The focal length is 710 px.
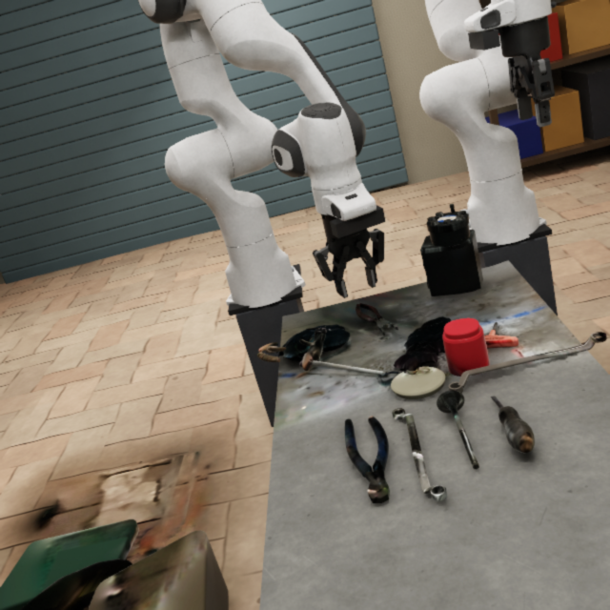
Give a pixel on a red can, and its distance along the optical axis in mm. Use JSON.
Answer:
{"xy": [473, 344], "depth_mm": 1066}

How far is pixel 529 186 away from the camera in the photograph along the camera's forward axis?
302.2 centimetres

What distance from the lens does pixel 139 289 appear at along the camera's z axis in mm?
2935

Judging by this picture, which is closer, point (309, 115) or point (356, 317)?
point (309, 115)

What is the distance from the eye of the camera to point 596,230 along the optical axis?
2.384 meters

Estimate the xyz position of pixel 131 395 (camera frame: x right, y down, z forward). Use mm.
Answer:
(-496, 257, 2025)

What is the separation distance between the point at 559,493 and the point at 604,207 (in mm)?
2018

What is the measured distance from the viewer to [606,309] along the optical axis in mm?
1853

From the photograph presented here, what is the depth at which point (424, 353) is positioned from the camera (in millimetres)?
1152

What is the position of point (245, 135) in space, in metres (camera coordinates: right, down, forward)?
(-0.123, -0.351, 1.472)

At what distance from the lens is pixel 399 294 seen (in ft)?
4.761

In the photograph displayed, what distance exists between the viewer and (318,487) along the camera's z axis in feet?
3.051

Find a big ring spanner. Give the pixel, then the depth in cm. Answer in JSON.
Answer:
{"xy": [457, 385], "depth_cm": 106.2}

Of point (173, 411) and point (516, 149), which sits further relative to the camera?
point (173, 411)

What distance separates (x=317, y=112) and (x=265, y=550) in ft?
2.272

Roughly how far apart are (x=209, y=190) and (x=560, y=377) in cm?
80.9

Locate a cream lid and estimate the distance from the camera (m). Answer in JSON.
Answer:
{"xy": [424, 376], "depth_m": 1.105}

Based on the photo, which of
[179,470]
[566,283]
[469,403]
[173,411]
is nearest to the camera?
[469,403]

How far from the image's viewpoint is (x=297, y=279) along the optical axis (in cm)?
164.8

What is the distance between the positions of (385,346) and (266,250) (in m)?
0.424

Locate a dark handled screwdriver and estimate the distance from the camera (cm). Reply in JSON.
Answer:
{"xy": [517, 432], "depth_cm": 86.7}

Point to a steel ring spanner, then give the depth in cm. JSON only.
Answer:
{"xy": [421, 474], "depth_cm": 88.9}
